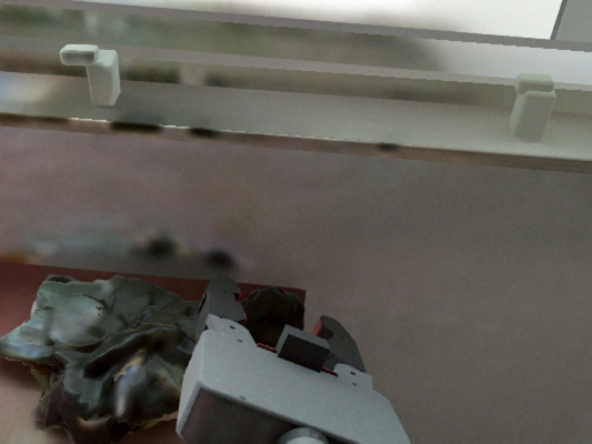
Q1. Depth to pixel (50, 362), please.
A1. 0.697 m

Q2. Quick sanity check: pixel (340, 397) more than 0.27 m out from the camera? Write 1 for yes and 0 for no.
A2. 1

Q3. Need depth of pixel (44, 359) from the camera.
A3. 0.697 m

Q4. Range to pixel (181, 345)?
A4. 0.696 m

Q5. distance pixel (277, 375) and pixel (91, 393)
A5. 0.237 m

